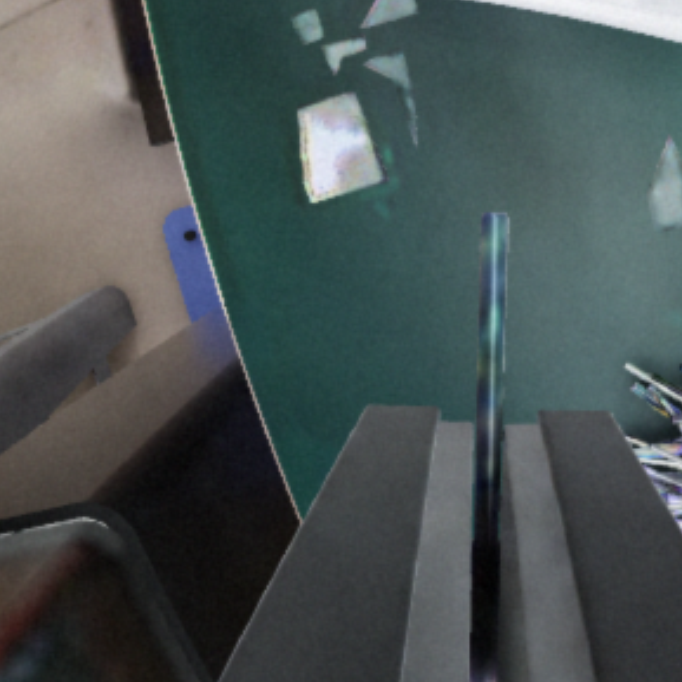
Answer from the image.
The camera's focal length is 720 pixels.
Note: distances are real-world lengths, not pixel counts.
What's the as-the-crow-flies distance from pixel 647,55 to pixel 215,501? Tell me briefly.
Best guess: 26.3cm.
What's the depth to pixel 31,673? Tell me briefly.
Maybe 19.1cm.
hey which is further back, pixel 8,164 or pixel 319,206
Tell me briefly.
Pixel 8,164 lies farther out.
